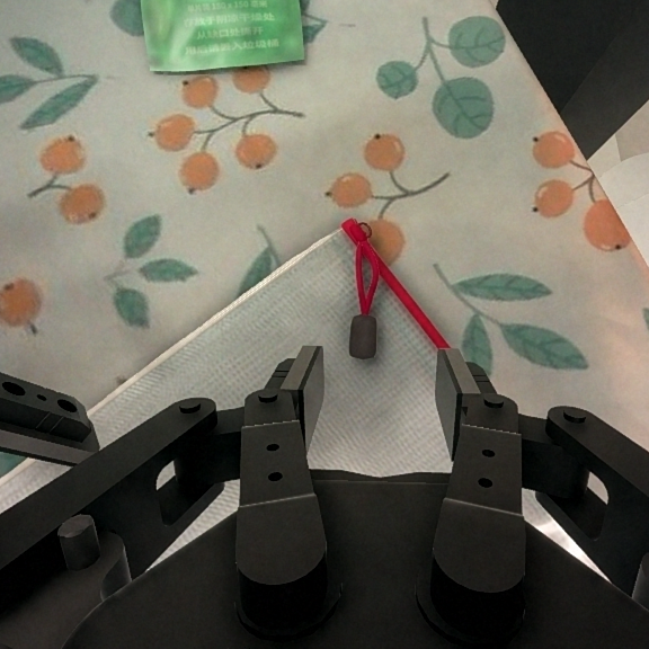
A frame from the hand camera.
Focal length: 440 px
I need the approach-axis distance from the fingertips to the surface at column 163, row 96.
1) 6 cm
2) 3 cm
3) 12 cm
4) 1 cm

3

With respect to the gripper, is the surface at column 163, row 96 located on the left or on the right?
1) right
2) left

2

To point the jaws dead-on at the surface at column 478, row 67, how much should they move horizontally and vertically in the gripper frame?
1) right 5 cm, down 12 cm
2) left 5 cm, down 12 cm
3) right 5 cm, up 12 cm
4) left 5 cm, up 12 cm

3

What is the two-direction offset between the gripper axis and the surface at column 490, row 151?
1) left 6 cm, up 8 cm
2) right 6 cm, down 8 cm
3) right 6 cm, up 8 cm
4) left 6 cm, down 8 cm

3

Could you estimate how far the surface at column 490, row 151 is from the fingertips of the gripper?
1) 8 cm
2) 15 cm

2

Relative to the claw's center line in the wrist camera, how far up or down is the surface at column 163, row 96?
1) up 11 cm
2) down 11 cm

1

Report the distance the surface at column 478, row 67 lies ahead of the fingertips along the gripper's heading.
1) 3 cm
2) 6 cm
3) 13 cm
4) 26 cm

3

